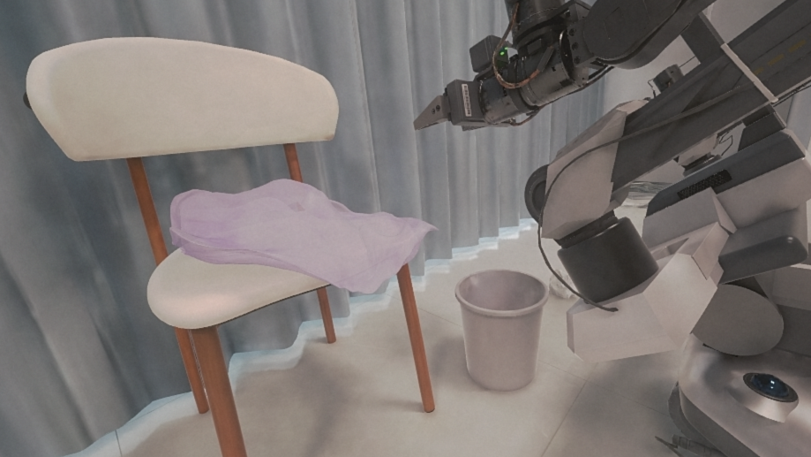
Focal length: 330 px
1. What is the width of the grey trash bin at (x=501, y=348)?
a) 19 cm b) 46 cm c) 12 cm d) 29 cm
a) 19 cm
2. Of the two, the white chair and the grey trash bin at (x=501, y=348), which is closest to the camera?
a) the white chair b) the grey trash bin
a) the white chair
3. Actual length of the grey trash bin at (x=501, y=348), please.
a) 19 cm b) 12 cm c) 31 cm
c) 31 cm
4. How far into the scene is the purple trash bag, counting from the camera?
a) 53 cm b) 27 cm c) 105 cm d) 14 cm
a) 53 cm
